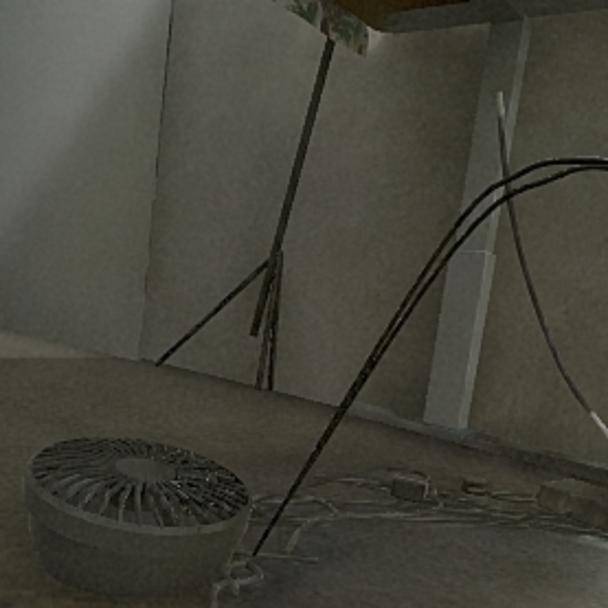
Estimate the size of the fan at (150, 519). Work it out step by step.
True span ≈ 18.3 cm
Endpoints: (28, 510), (247, 527)
Span in the image = √((247 − 28)² + (527 − 510)²) = 220 px
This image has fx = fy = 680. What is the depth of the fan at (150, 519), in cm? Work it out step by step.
Distance from the camera = focal length × true span / span in the image = 680 × 18.3 / 220 = 56.6 cm
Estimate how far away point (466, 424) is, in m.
1.402
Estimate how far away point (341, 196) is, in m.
1.598
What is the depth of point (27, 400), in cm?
128.8
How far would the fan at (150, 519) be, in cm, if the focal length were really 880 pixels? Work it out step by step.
Distance from the camera = focal length × true span / span in the image = 880 × 18.3 / 220 = 73.2 cm
